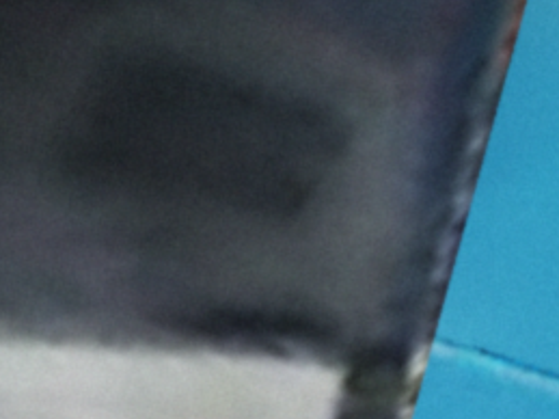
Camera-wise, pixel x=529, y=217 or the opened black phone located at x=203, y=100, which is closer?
opened black phone located at x=203, y=100

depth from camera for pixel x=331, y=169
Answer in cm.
7.3

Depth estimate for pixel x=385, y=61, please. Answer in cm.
7.0

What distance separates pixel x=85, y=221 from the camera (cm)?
7.2

